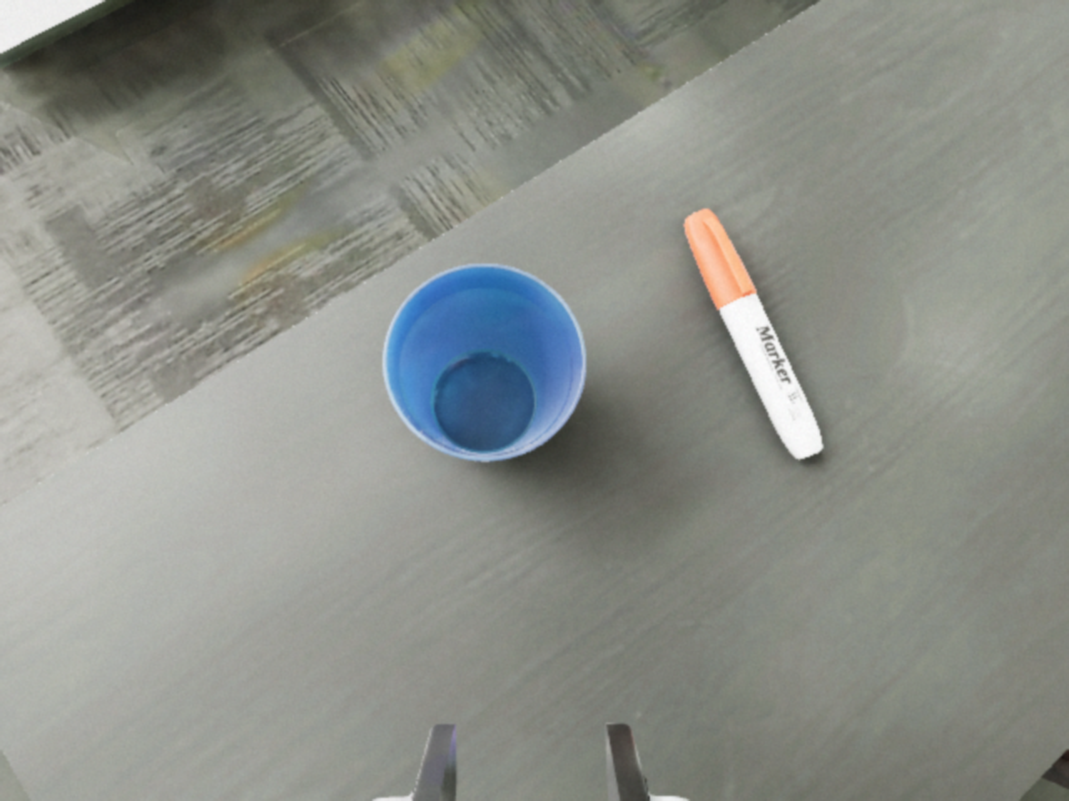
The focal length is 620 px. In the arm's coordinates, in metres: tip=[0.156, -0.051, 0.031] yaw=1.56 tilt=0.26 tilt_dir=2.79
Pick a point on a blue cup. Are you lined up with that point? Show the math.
Blue cup: pixel (501, 399)
Spot straight below the gripper: (511, 664)
Gap right in the image ≈ -0.005 m
Gap up in the image ≈ 0.124 m
Image right, in the arm's axes = (cos(yaw), sin(yaw)) = (cos(1.56), sin(1.56)) = (0.011, 1.000)
Image up, in the arm's axes = (-sin(yaw), cos(yaw)) = (-1.000, 0.011)
Move = gap right × image right + gap up × image up = -0.005 × (0.011, 1.000) + 0.124 × (-1.000, 0.011) = (-0.124, -0.004) m
New position = tip + move = (0.156, -0.051) + (-0.124, -0.004) = (0.032, -0.055) m
Length of the move = √((-0.124)² + (-0.004)²) = 0.124 m
Lined up (within 0.02 m)? 0.124 ≥ 0.02, so no
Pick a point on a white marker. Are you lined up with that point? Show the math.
White marker: pixel (759, 332)
Spot straight below the gripper: (511, 664)
Gap right in the image ≈ 0.122 m
Gap up in the image ≈ 0.157 m
Image right, in the arm's axes = (cos(yaw), sin(yaw)) = (cos(1.56), sin(1.56)) = (0.011, 1.000)
Image up, in the arm's axes = (-sin(yaw), cos(yaw)) = (-1.000, 0.011)
Move = gap right × image right + gap up × image up = 0.122 × (0.011, 1.000) + 0.157 × (-1.000, 0.011) = (-0.156, 0.124) m
New position = tip + move = (0.156, -0.051) + (-0.156, 0.124) = (0.000, 0.073) m
Length of the move = √((-0.156)² + 0.124²) = 0.199 m
Lined up (within 0.02 m)? 0.199 ≥ 0.02, so no
